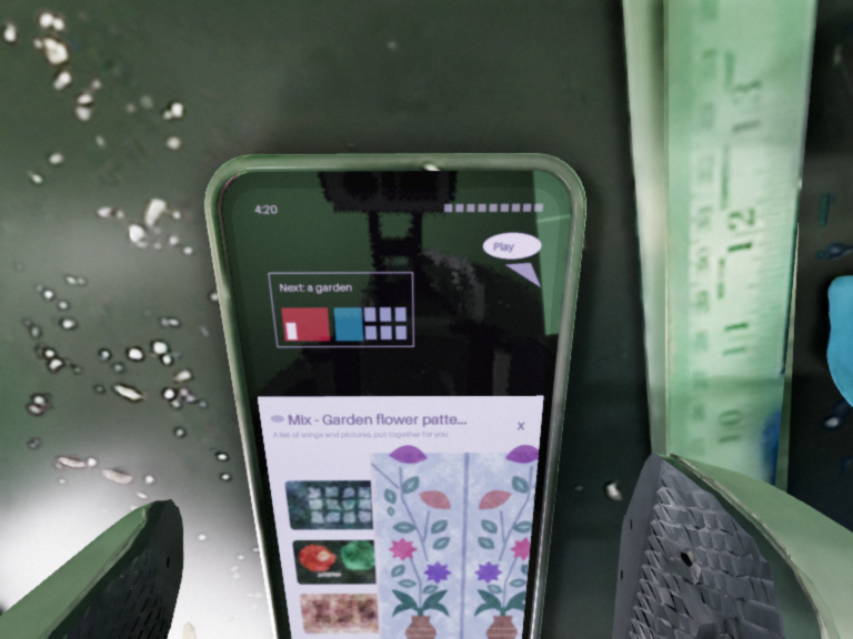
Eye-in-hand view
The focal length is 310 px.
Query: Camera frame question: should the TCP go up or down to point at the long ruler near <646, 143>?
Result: Up.
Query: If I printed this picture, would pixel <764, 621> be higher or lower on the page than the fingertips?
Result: Lower.
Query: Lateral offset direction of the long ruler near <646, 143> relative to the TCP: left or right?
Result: Right.
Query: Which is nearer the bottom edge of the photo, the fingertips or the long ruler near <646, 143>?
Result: The fingertips.
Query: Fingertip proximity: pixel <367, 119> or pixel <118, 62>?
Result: Pixel <367, 119>.
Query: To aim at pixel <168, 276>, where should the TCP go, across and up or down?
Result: 2.3 in left and 2.1 in up.
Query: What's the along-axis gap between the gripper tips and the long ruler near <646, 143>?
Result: 0.4 in.
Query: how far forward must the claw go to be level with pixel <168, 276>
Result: 0.5 in.
